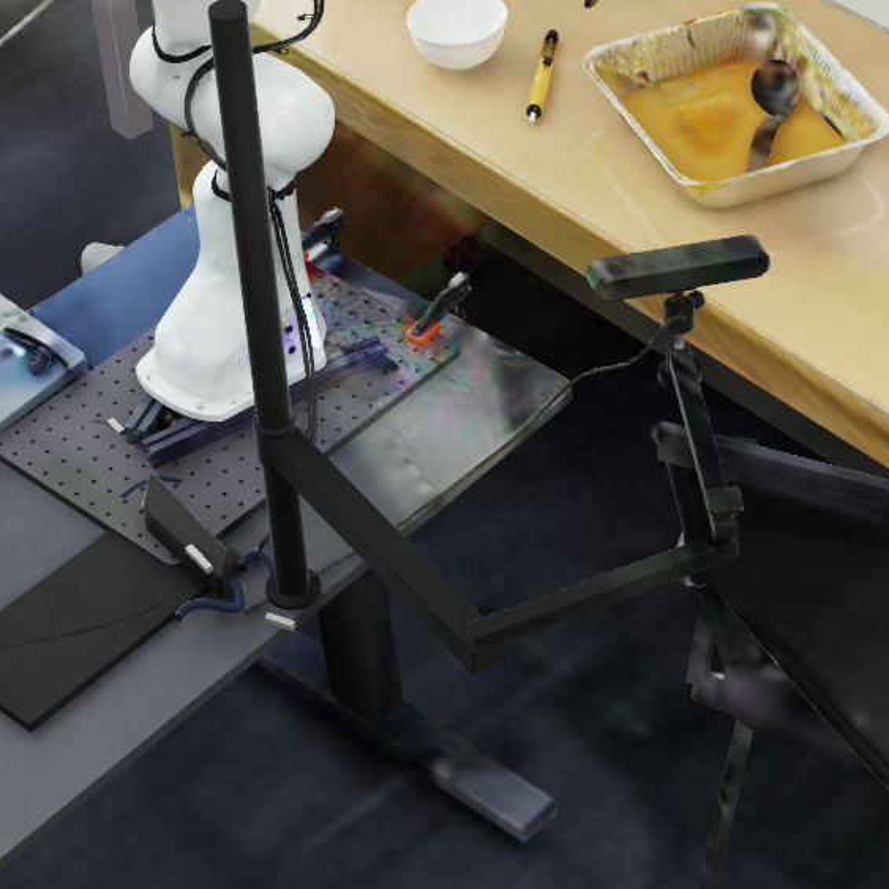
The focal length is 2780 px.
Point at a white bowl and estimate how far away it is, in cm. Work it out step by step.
Position in the image: (460, 22)
Endpoints: (416, 47), (503, 4)
Span in the image = √((503 - 416)² + (47 - 4)²) = 97 px
Real span ≈ 12.4 cm
Depth = focal length × real span / span in the image = 2780 × 12.4 / 97 = 355.4 cm
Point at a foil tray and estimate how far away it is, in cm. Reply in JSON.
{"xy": [686, 82], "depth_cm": 340.8}
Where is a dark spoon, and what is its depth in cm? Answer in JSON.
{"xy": [768, 79], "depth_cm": 337.3}
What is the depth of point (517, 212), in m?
3.320
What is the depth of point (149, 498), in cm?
294.8
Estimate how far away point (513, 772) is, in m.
3.628
